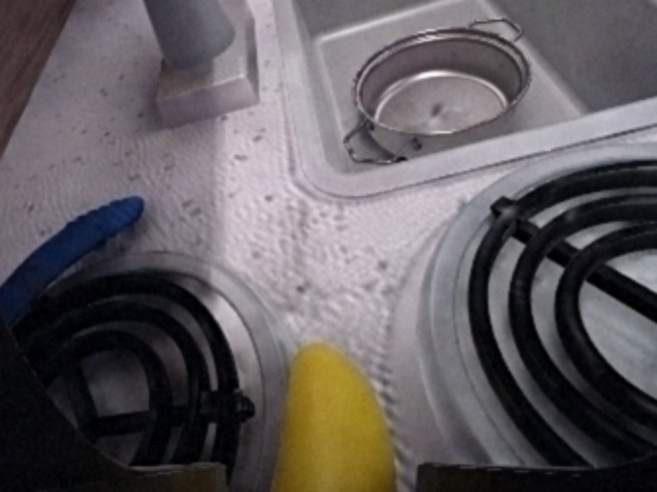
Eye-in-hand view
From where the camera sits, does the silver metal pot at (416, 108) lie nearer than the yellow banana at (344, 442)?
no

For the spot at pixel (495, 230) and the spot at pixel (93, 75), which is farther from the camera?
It's the spot at pixel (93, 75).

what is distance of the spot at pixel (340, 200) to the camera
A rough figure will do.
The spot at pixel (340, 200) sits about 18 cm away.

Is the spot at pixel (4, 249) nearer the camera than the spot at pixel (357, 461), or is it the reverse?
The nearer one is the spot at pixel (357, 461).

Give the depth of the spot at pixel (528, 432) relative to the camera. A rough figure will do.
Somewhere near 11 cm.

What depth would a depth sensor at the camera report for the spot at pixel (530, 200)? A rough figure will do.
Maybe 14 cm.

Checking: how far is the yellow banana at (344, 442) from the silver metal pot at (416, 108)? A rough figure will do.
About 24 cm, straight-line.

